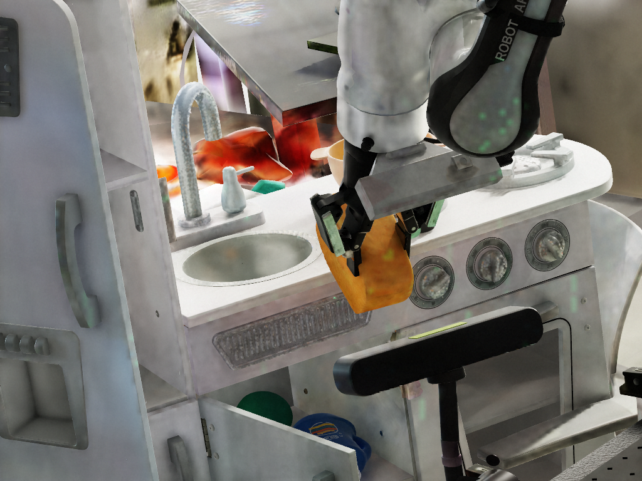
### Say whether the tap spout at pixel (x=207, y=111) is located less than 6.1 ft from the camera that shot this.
No.

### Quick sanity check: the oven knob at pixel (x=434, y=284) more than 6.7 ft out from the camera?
Yes.

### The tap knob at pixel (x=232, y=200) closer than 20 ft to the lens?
Yes.

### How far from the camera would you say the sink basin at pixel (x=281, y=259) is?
8.8 ft.

